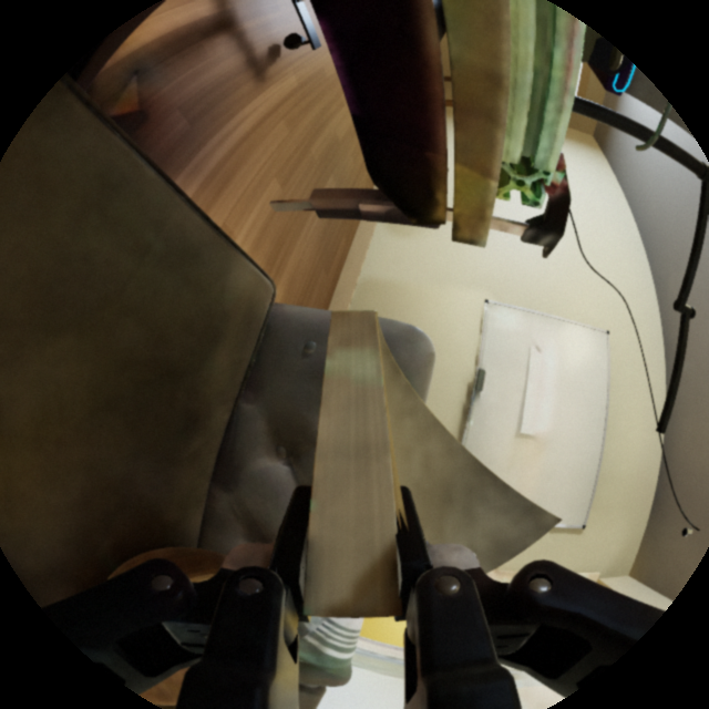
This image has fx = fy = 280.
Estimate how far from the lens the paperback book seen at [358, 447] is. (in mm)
Depth: 77 millimeters.
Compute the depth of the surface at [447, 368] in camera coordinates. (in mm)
Roughly 1471 millimeters from the viewpoint.
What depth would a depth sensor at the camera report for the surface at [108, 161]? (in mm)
Around 129 millimeters.
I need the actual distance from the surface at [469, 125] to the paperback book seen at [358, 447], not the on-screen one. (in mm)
Best guess: 159 millimeters.
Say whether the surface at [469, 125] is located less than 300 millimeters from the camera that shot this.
Yes.
